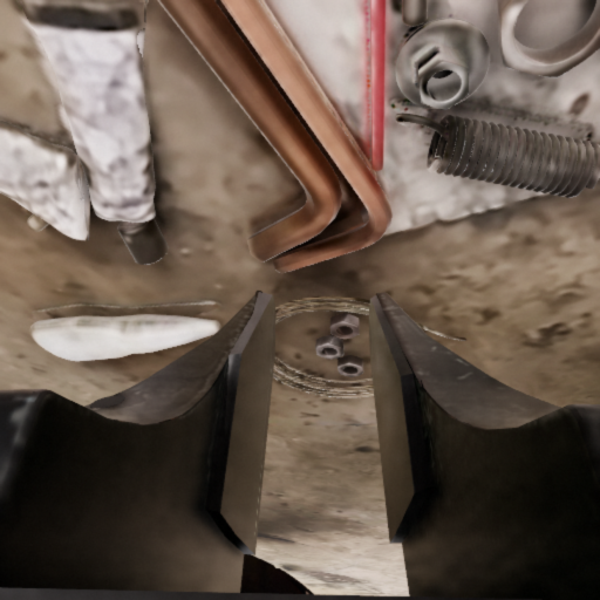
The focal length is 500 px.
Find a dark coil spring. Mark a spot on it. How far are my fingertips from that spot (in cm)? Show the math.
Where the fingertips would meet: at (319, 289), depth ≈ 14.2 cm
Dark coil spring: at (552, 154), depth ≈ 13.9 cm
Ahead = object depth − fingertip depth = 13.9 − 14.2 = -0.3 cm
Right of the fingertips ≈ 6.5 cm
Down from the fingertips ≈ -3.8 cm
Straight-line distance = √(ahead² + right² + down²) = √((-0.3)² + 6.5² + (-3.8)²) = 7.5 cm
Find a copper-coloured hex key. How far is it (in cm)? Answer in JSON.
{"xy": [212, 48], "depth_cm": 12.9}
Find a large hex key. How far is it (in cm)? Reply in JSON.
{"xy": [271, 35], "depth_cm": 12.3}
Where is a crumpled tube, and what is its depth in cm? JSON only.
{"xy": [95, 29], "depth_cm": 13.8}
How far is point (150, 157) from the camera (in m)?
0.165
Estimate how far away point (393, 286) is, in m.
0.215
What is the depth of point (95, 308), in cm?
25.5
